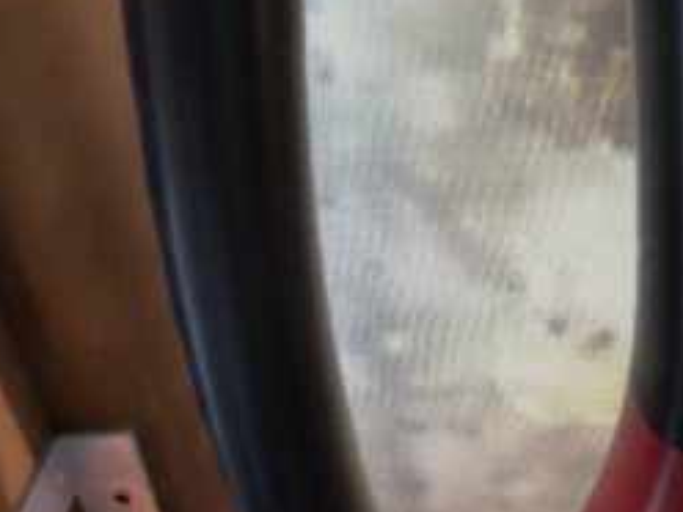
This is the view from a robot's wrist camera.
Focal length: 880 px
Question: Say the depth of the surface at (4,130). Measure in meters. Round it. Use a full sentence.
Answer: The camera depth at the surface at (4,130) is 0.13 metres.

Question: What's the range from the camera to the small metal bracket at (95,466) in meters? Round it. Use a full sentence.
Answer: The small metal bracket at (95,466) has a depth from the camera of 0.16 metres.

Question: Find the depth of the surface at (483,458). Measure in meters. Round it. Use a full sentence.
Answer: The camera depth at the surface at (483,458) is 0.12 metres.

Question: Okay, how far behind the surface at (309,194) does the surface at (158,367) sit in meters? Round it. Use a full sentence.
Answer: The camera's distance to the surface at (158,367) is greater than its distance to the surface at (309,194) by 0.08 metres.

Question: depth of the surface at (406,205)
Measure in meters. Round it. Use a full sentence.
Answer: The distance from the camera to the surface at (406,205) is 0.10 metres.

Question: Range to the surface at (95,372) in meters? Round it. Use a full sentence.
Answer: The surface at (95,372) lies at roughly 0.15 metres from the camera.

